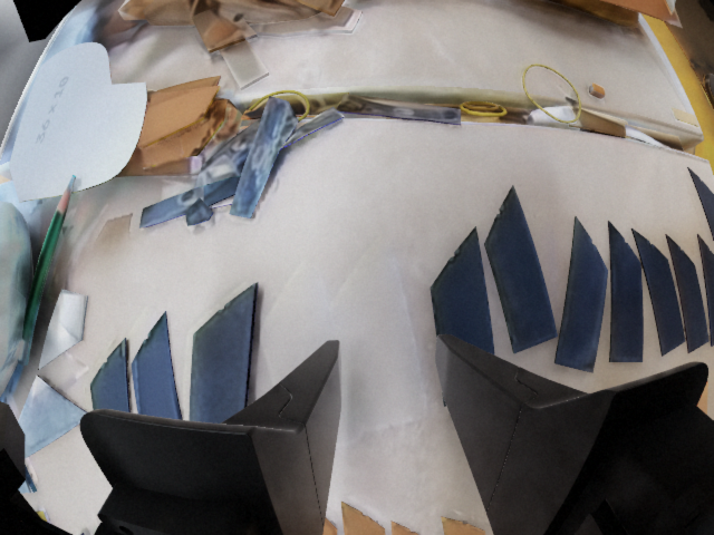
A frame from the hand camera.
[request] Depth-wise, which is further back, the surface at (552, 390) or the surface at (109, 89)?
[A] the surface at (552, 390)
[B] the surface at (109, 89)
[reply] [B] the surface at (109, 89)
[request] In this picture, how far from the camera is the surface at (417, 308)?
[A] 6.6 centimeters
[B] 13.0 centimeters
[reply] [B] 13.0 centimeters
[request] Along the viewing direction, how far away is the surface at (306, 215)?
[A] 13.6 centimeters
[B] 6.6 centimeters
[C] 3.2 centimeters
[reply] [A] 13.6 centimeters
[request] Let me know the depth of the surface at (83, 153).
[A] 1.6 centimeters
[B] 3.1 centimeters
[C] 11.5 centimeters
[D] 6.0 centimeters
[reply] [C] 11.5 centimeters
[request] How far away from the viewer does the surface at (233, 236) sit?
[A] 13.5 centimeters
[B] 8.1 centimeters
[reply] [A] 13.5 centimeters
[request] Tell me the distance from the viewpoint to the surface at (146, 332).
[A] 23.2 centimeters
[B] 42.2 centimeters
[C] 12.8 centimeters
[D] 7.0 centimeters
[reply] [C] 12.8 centimeters
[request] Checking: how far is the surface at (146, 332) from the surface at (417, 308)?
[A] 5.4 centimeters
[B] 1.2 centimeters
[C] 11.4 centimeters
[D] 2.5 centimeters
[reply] [C] 11.4 centimeters
